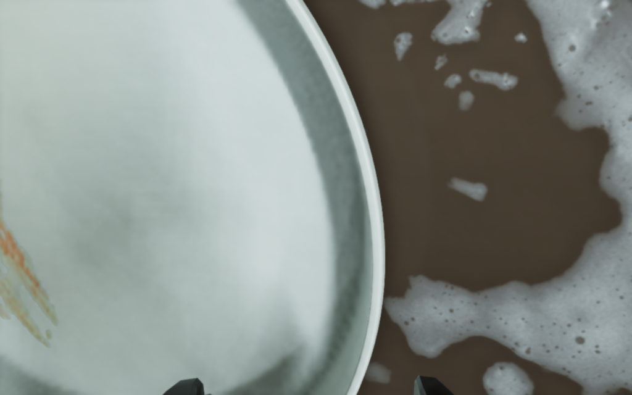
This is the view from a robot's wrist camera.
Input: Could you estimate how much farther pixel column 4, row 108 is from the camera than pixel column 594, row 271, in cm?
Output: 4.4
Input: Camera-to-pixel column 253, row 271 range, in cm?
Output: 17.1
Input: How far away from the viewer does pixel column 604, row 284 sit, in cm?
Output: 14.0
Input: Need the closer of pixel column 24, row 191 and pixel column 611, row 384 to the camera.
Output: pixel column 611, row 384
Input: Compute the depth of pixel column 419, row 42 in camera coordinates. Answer in cm.
Output: 14.0
Input: How far are pixel column 604, row 284 and pixel column 419, row 42 from each other, in cm?
Output: 6.6
